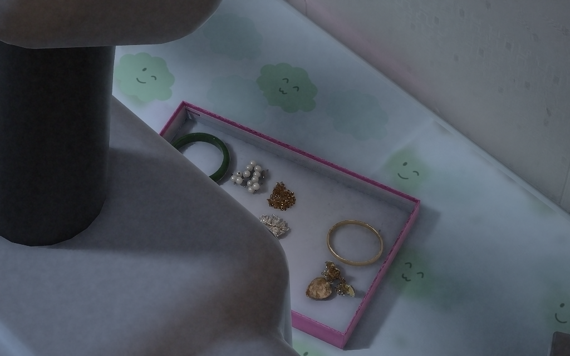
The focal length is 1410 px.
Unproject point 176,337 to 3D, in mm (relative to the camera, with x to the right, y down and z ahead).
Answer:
(-62, 91, 798)

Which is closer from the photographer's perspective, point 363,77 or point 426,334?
point 426,334

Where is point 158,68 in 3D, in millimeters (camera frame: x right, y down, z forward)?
(-156, -135, 1740)

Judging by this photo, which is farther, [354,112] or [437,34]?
[354,112]

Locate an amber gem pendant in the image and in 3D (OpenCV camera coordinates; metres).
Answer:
(324,290), at (0.044, 0.124, 1.547)

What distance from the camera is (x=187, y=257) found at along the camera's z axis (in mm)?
816

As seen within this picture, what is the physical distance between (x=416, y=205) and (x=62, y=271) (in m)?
0.820

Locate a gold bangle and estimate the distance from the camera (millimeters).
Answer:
[361, 263], 1571 millimeters

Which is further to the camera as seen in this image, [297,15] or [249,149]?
[297,15]

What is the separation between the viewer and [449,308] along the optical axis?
154.7 centimetres

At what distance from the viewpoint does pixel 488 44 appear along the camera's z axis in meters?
1.523

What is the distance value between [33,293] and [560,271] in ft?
2.914

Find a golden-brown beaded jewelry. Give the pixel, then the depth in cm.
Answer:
(279, 187), 163.3 cm

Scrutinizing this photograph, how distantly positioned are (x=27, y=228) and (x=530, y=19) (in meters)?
0.768

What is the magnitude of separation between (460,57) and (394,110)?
5.62 inches

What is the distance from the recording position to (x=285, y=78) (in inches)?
67.98

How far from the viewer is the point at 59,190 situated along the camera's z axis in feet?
2.569

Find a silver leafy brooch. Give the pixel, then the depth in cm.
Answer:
(262, 218), 160.8 cm

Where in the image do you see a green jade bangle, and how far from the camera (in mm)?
(225, 152), 1649 mm

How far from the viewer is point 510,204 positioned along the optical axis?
5.311 ft

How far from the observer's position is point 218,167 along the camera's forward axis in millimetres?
1655

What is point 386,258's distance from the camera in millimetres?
1581
